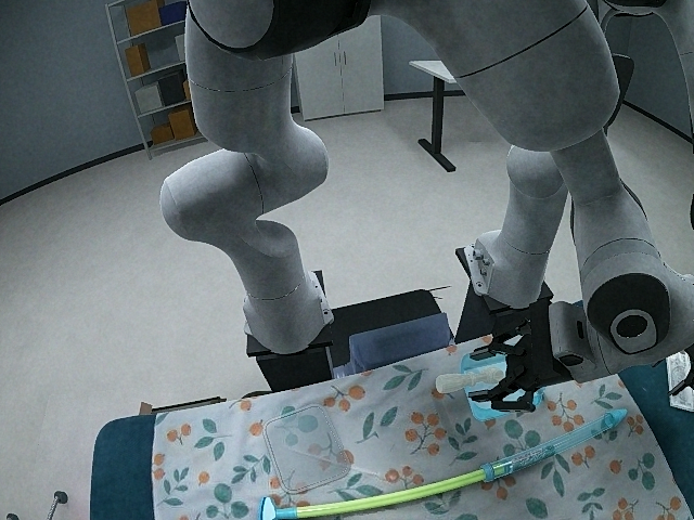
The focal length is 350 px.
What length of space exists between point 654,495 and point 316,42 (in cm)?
78.5

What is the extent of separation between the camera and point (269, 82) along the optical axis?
294 mm

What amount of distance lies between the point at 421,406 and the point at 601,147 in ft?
1.562

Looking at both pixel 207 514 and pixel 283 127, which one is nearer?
pixel 283 127

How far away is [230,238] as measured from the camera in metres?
0.455

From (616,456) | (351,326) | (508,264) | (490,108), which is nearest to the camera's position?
(490,108)

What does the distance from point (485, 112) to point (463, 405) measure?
19.75 inches

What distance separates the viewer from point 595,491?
379 millimetres

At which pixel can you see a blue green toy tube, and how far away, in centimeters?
(552, 446), 43.4 centimeters

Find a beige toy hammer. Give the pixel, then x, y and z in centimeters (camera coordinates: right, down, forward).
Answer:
(486, 377), at (23.4, 19.8, 53.3)

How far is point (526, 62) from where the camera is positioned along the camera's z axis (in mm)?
147

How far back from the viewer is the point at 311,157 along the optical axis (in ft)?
1.505

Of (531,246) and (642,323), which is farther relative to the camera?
(531,246)

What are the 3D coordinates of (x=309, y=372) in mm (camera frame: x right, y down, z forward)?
(-78, 234, 702)

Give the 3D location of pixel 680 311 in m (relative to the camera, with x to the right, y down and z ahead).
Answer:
(0.326, 0.050, 0.228)

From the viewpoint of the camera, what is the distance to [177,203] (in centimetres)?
39.4

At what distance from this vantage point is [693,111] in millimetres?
281

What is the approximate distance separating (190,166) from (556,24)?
0.422 m

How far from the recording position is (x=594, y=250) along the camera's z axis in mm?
284
